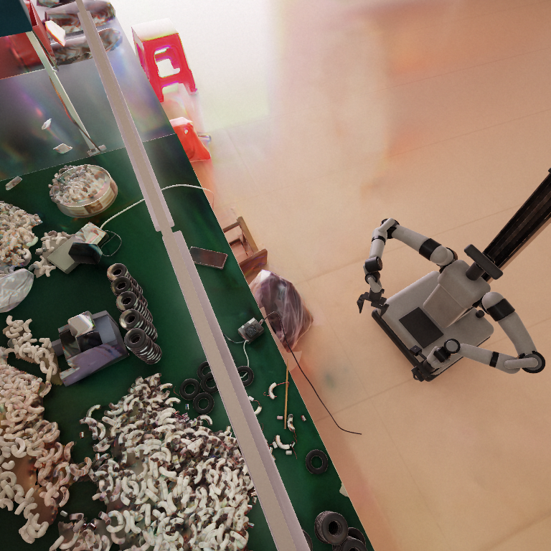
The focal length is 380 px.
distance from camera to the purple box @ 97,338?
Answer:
approx. 1.30 m
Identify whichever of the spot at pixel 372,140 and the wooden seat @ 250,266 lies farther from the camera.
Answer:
the spot at pixel 372,140
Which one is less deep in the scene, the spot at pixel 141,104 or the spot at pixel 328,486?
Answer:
the spot at pixel 328,486
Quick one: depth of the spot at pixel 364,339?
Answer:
approx. 2.23 m
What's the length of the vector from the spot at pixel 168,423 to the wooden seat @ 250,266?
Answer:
approx. 1.26 m
